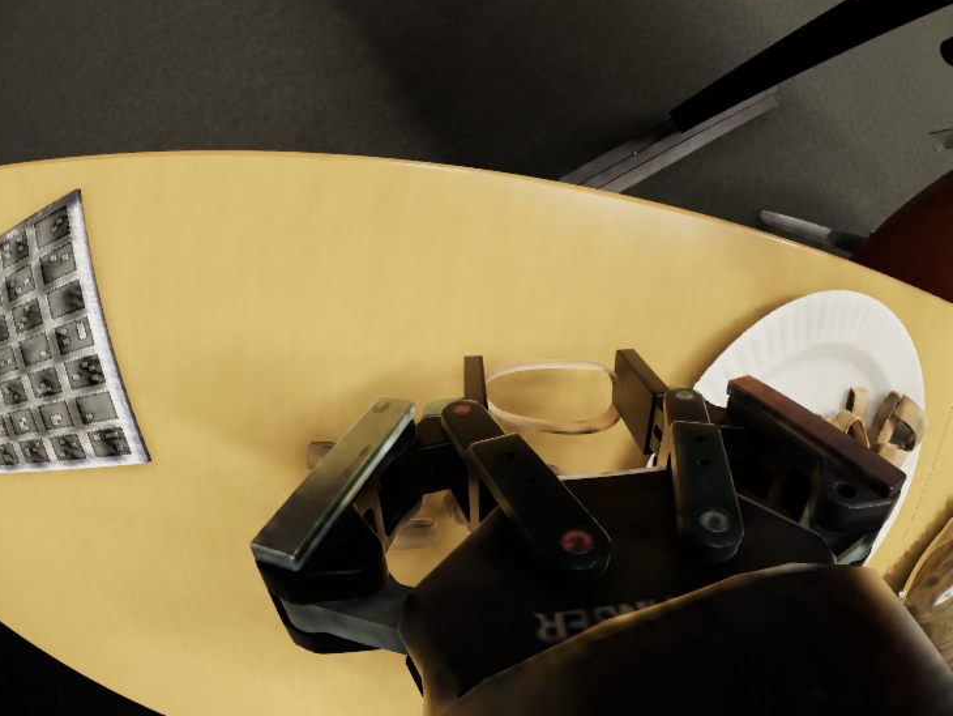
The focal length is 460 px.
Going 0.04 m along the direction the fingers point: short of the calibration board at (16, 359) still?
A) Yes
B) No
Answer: B
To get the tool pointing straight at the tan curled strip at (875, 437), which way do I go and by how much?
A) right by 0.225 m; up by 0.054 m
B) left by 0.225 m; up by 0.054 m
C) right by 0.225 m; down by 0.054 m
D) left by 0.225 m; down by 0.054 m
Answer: C
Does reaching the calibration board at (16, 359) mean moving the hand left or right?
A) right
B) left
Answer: B
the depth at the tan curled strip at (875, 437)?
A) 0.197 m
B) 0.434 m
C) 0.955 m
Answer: A
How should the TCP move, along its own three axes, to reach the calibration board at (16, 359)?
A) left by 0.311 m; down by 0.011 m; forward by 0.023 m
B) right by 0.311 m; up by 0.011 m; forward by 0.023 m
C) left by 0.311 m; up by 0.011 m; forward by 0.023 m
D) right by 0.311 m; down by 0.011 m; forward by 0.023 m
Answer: A
